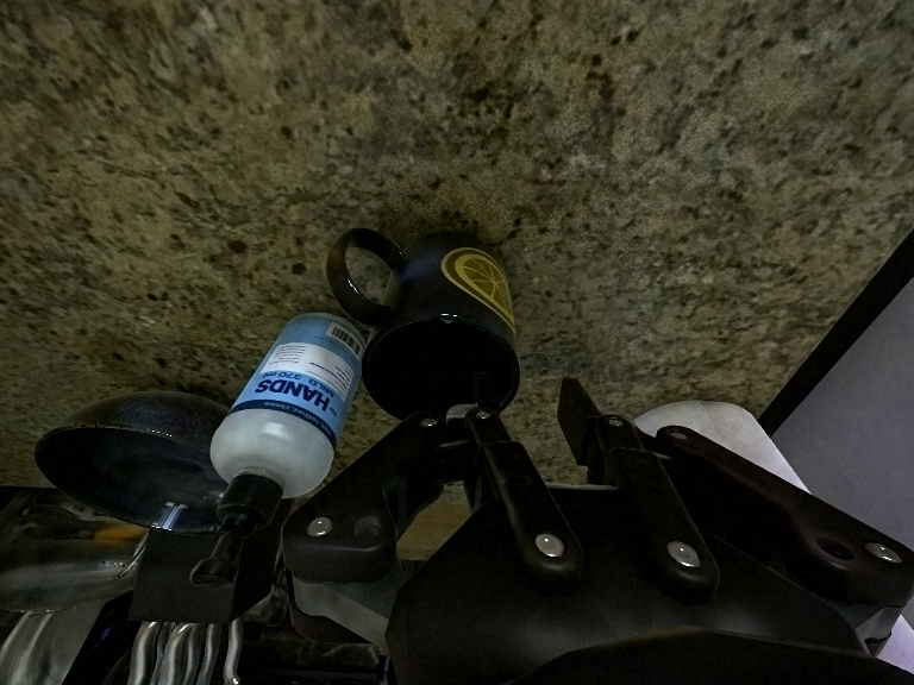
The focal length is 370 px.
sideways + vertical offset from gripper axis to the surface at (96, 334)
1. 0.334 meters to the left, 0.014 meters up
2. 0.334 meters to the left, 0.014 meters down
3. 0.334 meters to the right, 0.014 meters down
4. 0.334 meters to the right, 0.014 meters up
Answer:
2
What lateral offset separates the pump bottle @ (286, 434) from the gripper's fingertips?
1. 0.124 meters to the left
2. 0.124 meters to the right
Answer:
1
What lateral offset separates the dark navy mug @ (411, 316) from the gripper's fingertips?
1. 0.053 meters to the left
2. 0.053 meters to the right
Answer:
1
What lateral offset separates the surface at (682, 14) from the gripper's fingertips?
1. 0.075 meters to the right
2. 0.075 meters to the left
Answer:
1
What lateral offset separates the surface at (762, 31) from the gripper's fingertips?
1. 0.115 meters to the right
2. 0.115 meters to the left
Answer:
1
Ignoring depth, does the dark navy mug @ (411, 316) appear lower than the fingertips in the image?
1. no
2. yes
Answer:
1
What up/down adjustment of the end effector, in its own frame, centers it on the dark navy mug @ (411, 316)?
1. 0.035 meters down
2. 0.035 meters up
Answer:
2
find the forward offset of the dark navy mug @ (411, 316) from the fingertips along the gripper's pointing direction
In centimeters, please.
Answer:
0.9 centimeters
